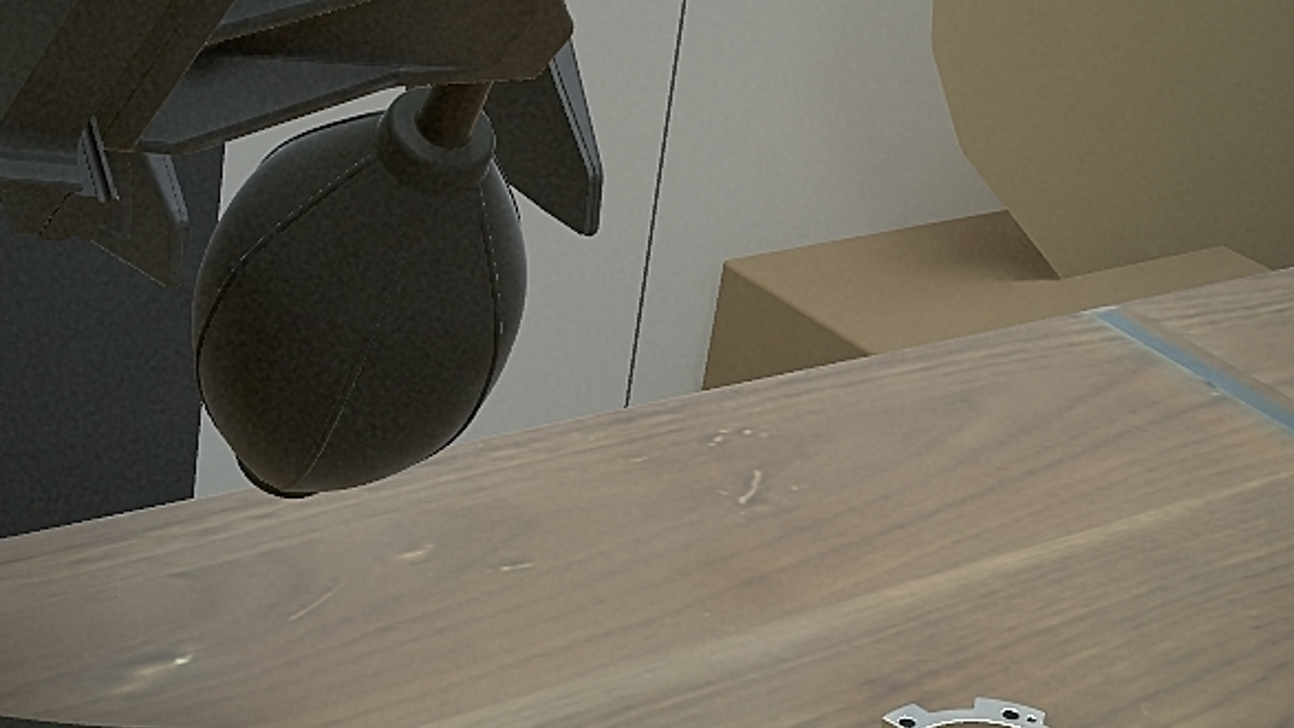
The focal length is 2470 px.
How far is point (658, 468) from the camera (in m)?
0.66
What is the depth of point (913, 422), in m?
0.71
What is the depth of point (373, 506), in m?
0.62
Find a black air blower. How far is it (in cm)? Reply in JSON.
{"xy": [353, 318], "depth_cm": 38.0}
